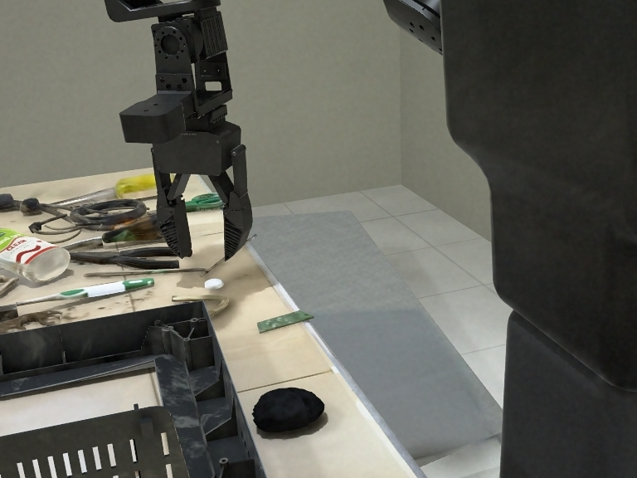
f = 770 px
What's the z-distance of the small black cloth at (293, 406) from the camera?
=> 61.4 cm
Calculate the distance from the spot at pixel (153, 424) to the spot at pixel (611, 68).
=> 37.2 cm
Who is nearer to the camera, the small green circuit board at (275, 321) or the thin metal rod at (196, 270)?
=> The small green circuit board
In terms of depth, which comes first from the camera: the spot at pixel (221, 17) or the spot at pixel (499, 95)?
=> The spot at pixel (499, 95)
Would you say the spot at pixel (198, 34) sits under 100 cm away from the camera? (yes/no)
=> Yes
Quick one: depth of the hand gel bottle at (25, 263)?
=> 90.3 cm
